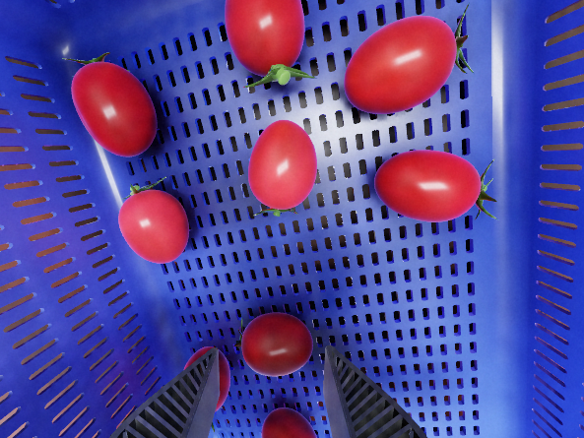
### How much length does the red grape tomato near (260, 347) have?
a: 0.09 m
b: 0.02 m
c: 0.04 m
c

